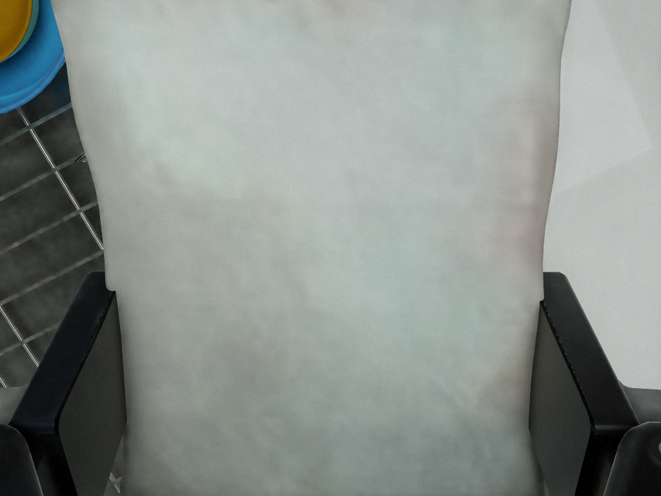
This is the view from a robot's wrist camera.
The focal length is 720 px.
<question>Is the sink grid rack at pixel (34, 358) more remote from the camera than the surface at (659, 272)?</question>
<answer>Yes.</answer>
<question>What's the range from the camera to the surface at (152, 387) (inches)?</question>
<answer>4.7 inches.</answer>
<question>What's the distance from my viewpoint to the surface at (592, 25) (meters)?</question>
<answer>Maybe 0.185 meters.</answer>
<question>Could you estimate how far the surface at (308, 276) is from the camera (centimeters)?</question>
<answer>I'd estimate 11.3 centimeters.</answer>
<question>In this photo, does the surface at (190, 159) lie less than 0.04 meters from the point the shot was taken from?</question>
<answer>No.</answer>
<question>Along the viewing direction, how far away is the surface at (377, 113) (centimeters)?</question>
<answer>Around 10.7 centimeters.</answer>
